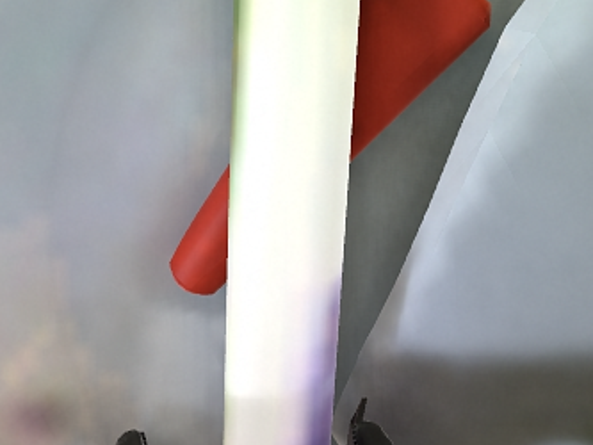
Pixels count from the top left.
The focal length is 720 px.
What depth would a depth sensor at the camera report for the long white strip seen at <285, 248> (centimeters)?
9 centimeters

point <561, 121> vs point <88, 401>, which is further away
point <88, 401>

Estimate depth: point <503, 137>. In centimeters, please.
9 centimeters

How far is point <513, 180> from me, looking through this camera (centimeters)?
9 centimeters

